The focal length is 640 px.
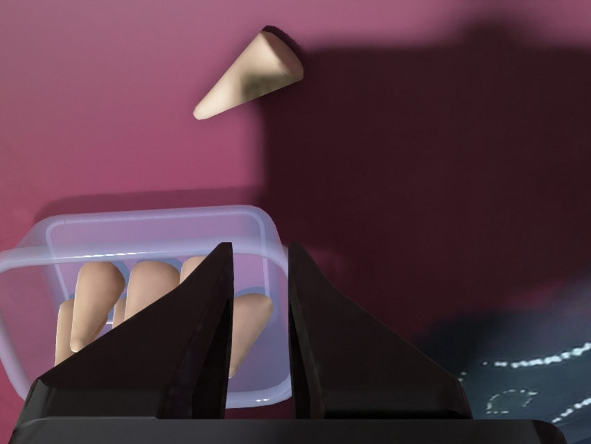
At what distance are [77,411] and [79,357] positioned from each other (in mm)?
13

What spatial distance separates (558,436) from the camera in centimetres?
8.0

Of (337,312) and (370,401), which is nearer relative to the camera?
(370,401)

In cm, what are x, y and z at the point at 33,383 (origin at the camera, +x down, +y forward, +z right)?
(2.2, 8.6, -3.6)

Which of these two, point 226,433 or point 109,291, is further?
point 109,291

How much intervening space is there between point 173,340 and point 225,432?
0.077ft

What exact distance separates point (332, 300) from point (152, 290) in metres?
0.13

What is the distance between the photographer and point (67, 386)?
8.4 cm

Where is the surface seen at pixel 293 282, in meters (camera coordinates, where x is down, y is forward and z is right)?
(0.012, 0.130, 0.000)

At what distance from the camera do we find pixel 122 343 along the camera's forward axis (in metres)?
0.10

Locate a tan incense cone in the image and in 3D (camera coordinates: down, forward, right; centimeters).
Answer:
(278, 62), at (-4.6, 18.6, -0.5)

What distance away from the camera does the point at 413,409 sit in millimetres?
82

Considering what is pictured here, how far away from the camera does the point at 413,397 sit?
0.08m

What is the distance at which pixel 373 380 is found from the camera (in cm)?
8.6

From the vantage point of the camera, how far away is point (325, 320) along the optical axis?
0.350ft

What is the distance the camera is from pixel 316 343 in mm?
98

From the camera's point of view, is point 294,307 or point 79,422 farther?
point 294,307

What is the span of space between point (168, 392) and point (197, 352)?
2.2 centimetres
